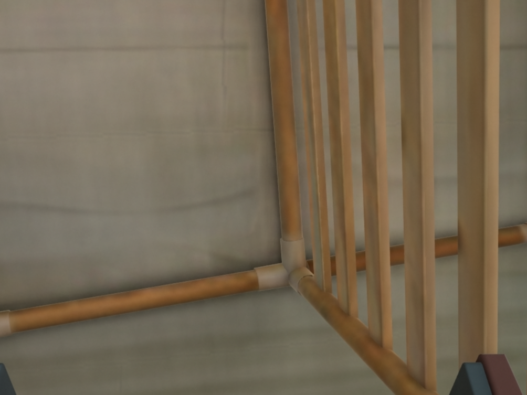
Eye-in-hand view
* **fingertips to point (470, 171) along approach axis:** 5.4in
* **side shift to align with point (285, 172):** 1.9in to the right
* **L/R offset from the fingertips to point (470, 171):** 4.1in to the right
* **point (285, 172) depth along approach from fingertips:** 12.9in
* **claw tip to point (370, 27) distance:** 10.7in
